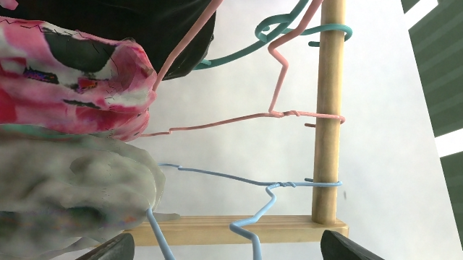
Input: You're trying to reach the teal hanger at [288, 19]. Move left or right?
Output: Right
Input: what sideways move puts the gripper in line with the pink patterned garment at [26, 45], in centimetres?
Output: Left: 12.1 centimetres
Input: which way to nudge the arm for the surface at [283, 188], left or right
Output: Right
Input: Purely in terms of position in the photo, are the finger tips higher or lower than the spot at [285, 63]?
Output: Lower
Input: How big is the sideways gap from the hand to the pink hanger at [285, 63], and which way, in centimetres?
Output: Right: 3.7 centimetres
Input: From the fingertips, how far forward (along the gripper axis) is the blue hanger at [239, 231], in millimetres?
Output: 21 millimetres
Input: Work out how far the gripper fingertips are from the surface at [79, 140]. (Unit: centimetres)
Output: 19.6 centimetres
